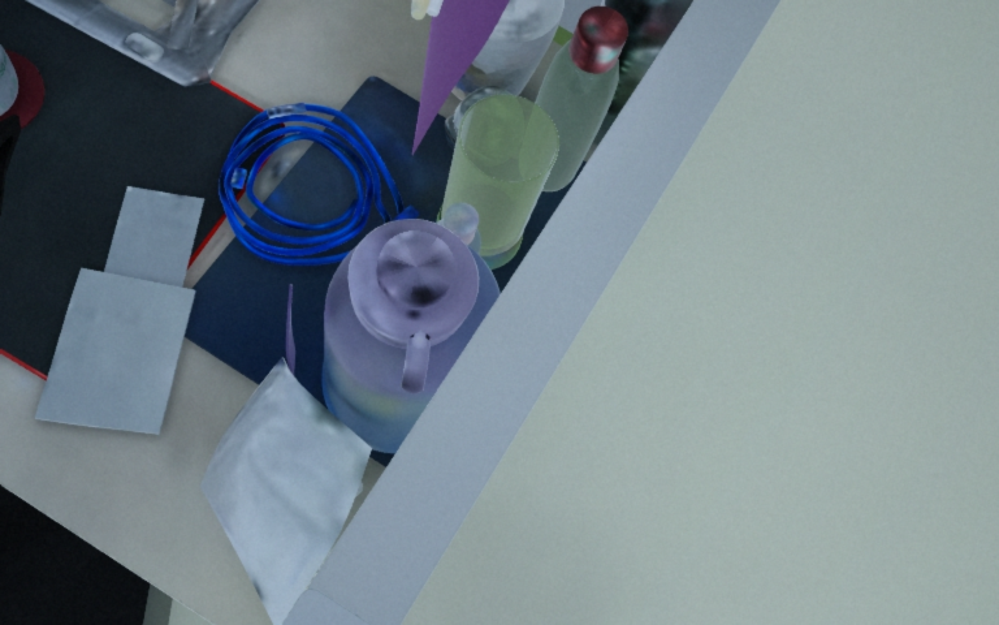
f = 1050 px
Prompt: I need the width of the flat light grey square at pixel (x=137, y=293). A rough figure will do.
Response: 4 in.

Prompt: how long the flat light grey square at pixel (x=137, y=293) is? A rough figure will do.
Response: 8 in.

Prompt: In three-dimensional space, how far apart are the white wrinkled sheet at pixel (x=305, y=465) and the blue coiled cable at pixel (x=281, y=115)? A rough figure will do.
Response: 13 in.

Prompt: distance camera the white wrinkled sheet at pixel (x=305, y=465)
A rough figure will do.
Response: 28 in.

Prompt: Which is farther out, the blue coiled cable at pixel (x=281, y=115) or the slim red-capped bottle at pixel (x=599, y=42)?
Response: The blue coiled cable.

